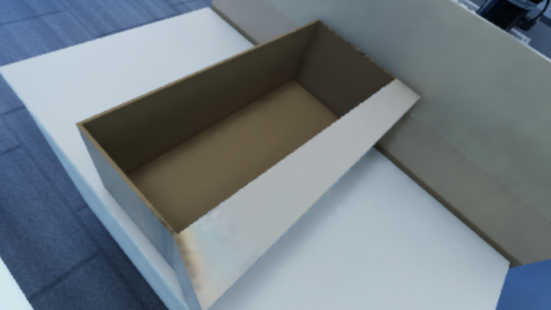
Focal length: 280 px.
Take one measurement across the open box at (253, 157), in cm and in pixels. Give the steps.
Actual size ≈ 23.2 cm
Opposite edges: (177, 80), (307, 211)
Apparent size = √((307 - 177)² + (211 - 80)²) = 185 px
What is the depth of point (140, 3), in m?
1.602
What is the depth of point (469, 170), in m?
0.486
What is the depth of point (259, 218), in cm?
28.8
